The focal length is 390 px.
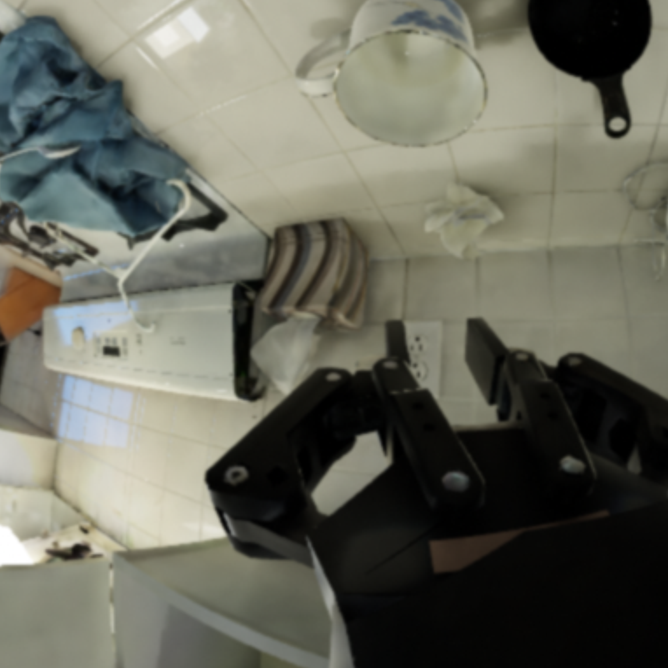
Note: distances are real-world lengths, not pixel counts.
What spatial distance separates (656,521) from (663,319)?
0.547 m

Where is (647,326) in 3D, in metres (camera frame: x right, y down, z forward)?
(0.422, -0.005, 0.402)

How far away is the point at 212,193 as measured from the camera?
512mm

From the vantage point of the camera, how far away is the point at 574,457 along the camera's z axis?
6.8 centimetres

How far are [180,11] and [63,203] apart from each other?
26.3 cm

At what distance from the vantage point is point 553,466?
2.64 inches

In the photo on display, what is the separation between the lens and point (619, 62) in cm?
16.8

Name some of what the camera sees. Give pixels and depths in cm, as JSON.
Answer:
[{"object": "crumpled sheet", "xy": [455, 224], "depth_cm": 45.3}, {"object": "wooden knife block", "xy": [16, 284], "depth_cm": 87.0}, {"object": "blue cloth", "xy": [88, 180], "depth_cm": 34.7}, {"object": "grate", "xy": [69, 263], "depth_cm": 78.7}, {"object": "white mug", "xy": [392, 46], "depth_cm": 23.8}, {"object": "black container", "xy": [602, 39], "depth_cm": 17.4}]

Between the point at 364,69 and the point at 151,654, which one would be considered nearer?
the point at 364,69

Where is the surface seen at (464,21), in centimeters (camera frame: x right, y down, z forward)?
(7.7, -19.1, 17.3)

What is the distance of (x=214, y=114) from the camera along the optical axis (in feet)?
1.118

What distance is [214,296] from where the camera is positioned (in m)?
0.548

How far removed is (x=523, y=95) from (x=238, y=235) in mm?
480

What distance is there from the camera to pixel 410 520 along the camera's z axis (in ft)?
0.231

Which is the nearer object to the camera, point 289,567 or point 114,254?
point 289,567

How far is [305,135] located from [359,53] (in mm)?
145

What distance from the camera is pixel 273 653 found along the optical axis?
223 mm

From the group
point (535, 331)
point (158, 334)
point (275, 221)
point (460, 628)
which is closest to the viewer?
point (460, 628)
